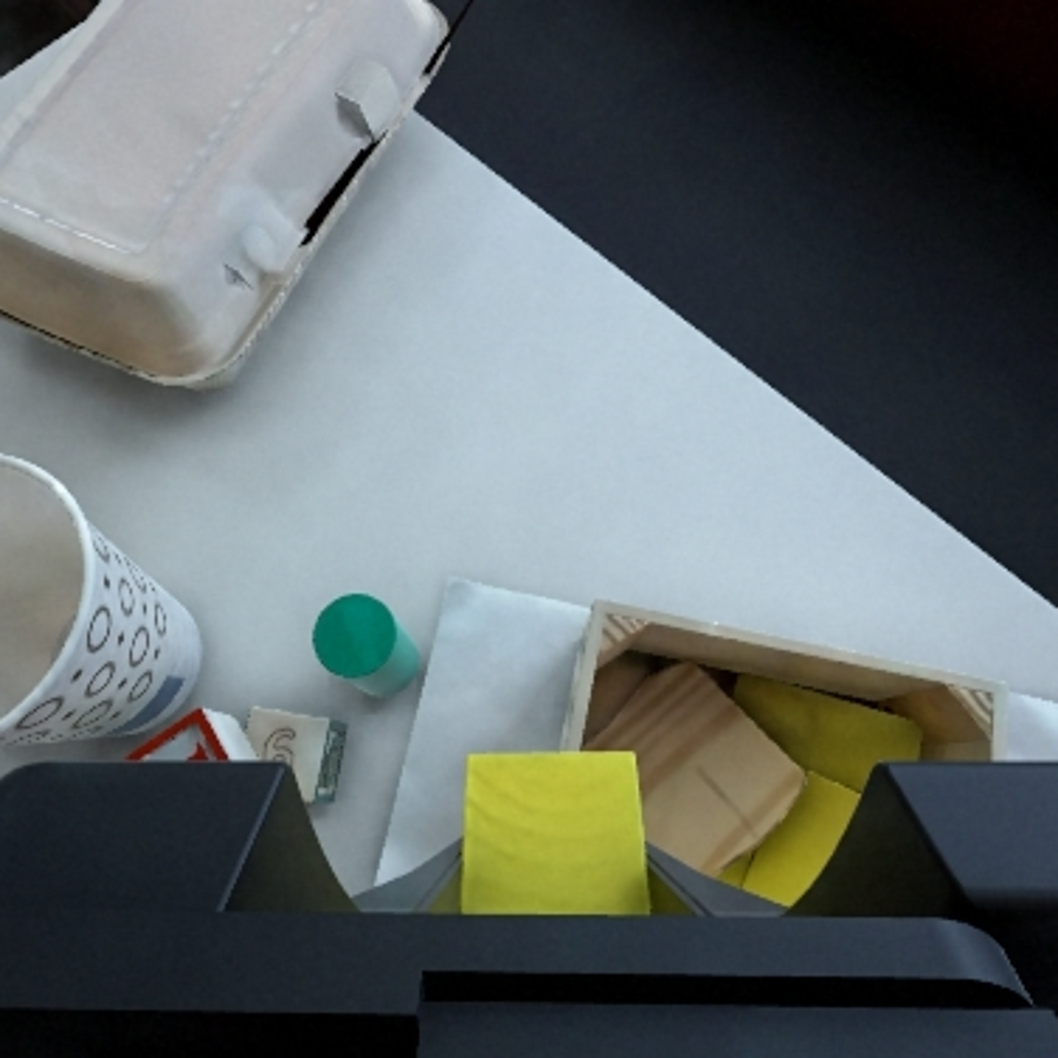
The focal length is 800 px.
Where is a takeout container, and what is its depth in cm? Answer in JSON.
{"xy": [249, 43], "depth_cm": 34.0}
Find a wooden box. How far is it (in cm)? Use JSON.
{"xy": [614, 676], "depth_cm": 31.1}
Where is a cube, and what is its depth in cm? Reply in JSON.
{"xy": [265, 727], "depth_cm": 28.9}
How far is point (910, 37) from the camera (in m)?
0.710
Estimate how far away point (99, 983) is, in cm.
3.8
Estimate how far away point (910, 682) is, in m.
0.260
